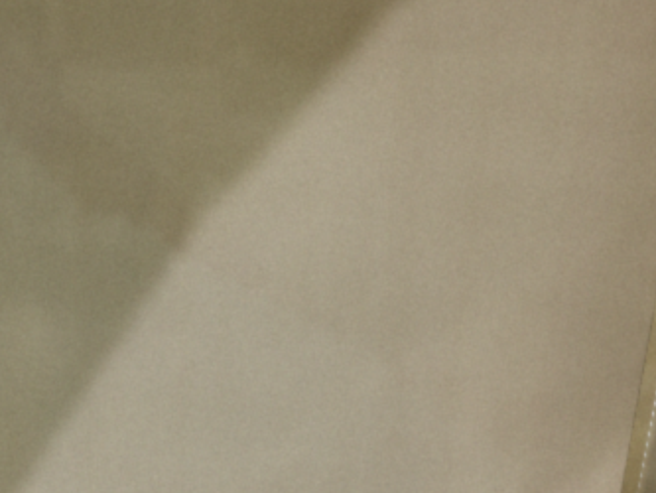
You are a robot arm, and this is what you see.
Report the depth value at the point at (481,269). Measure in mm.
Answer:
That's 139 mm.
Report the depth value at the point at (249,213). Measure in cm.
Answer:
Around 11.9 cm.
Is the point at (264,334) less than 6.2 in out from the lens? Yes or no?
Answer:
Yes
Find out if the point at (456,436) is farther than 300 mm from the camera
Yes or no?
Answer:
No
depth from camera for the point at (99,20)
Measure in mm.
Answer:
About 104 mm.
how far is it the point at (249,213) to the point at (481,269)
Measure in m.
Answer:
Somewhere around 0.027 m.
